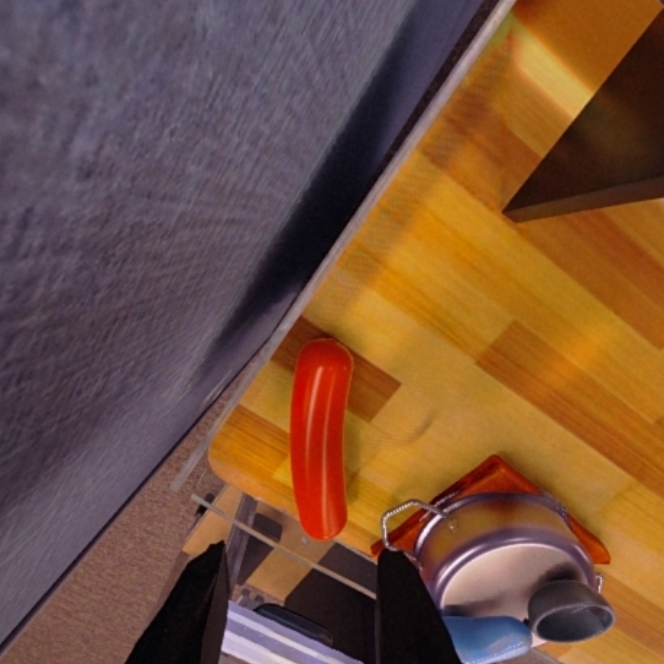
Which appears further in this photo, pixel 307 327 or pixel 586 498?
pixel 586 498

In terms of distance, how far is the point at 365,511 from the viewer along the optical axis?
0.21 metres

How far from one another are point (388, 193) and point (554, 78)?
0.08 metres

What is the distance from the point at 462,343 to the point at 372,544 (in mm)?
138

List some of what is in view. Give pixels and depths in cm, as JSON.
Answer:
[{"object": "red sausage", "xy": [326, 460], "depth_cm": 16.7}, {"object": "grey scoop", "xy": [553, 618], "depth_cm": 17.5}]

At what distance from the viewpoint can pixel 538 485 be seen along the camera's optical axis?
0.20 meters

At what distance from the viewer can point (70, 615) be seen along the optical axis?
0.96 m

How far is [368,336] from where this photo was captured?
0.588 ft

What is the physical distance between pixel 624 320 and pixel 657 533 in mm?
144

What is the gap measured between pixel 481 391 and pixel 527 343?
0.110 ft

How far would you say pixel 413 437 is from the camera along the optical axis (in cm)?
19.5

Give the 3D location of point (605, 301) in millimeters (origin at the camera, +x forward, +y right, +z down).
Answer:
(174, 134, -14)

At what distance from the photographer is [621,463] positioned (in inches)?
7.86

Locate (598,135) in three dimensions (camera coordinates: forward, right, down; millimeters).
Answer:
(125, 93, -68)

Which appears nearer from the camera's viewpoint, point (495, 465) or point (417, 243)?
point (417, 243)

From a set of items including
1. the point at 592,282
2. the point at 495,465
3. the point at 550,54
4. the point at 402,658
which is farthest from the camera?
the point at 495,465

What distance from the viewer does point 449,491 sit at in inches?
7.92

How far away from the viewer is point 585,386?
18.6 centimetres
